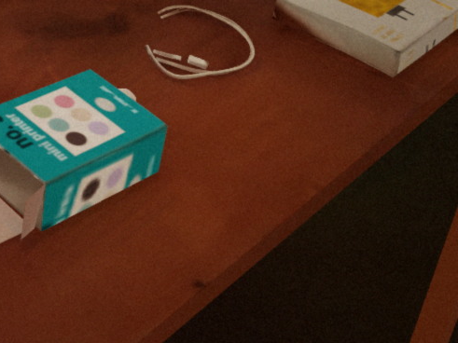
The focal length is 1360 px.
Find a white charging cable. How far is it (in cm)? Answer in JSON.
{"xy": [164, 71], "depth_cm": 118.9}
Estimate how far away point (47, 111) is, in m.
1.057
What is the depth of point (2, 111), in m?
1.051
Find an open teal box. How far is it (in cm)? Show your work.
Location: (41, 157)
Endpoints: (14, 98), (74, 215)
Span in pixels = √((74 − 14)² + (215 − 98)²) = 131 px
Actual span ≈ 10.7 cm
Distance from the camera = focal length × actual span / span in pixels = 1360 × 10.7 / 131 = 111.1 cm
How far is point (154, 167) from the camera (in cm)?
107.8
